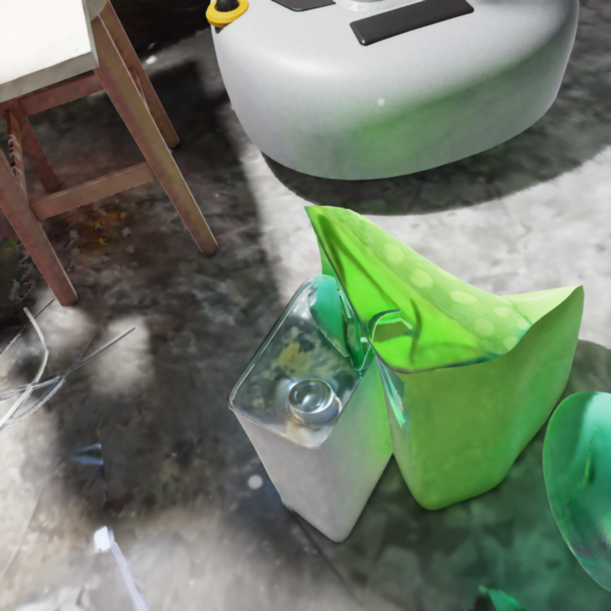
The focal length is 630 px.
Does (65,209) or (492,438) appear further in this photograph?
(65,209)

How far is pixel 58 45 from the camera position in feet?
1.944

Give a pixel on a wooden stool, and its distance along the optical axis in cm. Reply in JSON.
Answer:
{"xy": [141, 112], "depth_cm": 88.3}

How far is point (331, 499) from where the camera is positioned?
667 millimetres

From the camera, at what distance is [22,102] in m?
1.110

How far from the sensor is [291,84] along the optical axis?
92.9cm

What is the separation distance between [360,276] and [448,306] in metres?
0.091

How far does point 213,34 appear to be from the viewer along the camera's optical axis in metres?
1.060

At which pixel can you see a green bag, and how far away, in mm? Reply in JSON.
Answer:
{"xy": [481, 344], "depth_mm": 578}

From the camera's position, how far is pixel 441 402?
58.3cm

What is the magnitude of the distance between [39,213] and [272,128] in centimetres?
38.0

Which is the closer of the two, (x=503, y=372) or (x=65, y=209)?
(x=503, y=372)

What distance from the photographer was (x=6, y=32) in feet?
2.054

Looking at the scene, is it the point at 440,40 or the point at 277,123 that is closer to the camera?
the point at 440,40

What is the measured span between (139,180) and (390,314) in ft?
1.827

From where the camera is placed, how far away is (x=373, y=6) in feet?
3.124

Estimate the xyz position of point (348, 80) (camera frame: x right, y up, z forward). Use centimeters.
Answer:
(6.2, 32.1, 90.4)

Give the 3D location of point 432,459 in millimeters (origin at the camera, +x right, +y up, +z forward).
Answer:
(133, -162, 667)

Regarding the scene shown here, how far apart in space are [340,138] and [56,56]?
1.550 feet
